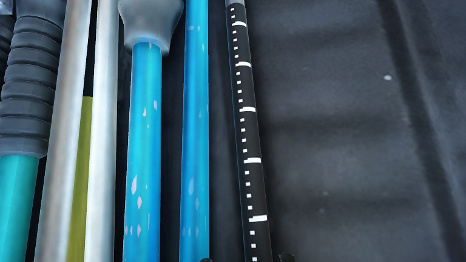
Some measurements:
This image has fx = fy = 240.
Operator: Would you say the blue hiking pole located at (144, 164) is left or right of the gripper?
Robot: left
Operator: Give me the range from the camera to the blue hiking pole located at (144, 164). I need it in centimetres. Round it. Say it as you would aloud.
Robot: twelve centimetres
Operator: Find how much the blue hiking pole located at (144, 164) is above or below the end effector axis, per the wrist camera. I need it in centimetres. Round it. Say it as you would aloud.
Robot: two centimetres up
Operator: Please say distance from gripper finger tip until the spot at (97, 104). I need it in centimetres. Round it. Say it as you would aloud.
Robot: twelve centimetres
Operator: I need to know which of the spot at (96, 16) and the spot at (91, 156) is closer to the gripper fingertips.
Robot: the spot at (91, 156)
